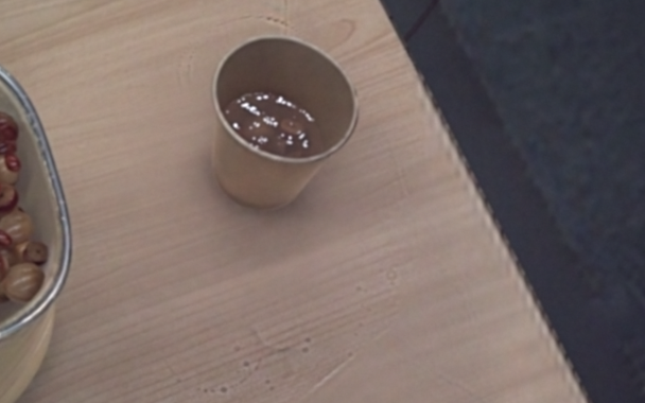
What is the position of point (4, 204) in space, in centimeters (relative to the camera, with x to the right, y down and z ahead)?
(-13.7, 0.1, 59.3)

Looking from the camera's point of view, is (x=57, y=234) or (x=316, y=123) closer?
(x=57, y=234)

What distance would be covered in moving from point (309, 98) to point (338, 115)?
2.6 centimetres

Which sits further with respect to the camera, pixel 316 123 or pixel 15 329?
pixel 316 123

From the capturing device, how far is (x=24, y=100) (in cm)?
61.0

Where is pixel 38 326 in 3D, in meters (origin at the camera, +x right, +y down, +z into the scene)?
(-0.123, 0.054, 0.598)

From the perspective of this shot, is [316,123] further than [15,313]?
Yes

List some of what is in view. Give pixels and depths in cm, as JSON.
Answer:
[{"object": "brown paper cup", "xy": [304, 100], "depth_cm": 74.0}]

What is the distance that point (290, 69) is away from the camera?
725mm

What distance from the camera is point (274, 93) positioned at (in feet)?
2.447

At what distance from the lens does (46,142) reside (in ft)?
1.981

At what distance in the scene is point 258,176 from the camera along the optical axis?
2.317 feet

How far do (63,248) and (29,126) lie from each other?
0.199ft

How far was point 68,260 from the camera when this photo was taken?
22.96 inches

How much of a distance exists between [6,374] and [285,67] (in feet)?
0.717

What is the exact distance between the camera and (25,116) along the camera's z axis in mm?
610

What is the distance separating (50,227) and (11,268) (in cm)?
2.5

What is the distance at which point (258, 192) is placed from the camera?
0.727 metres
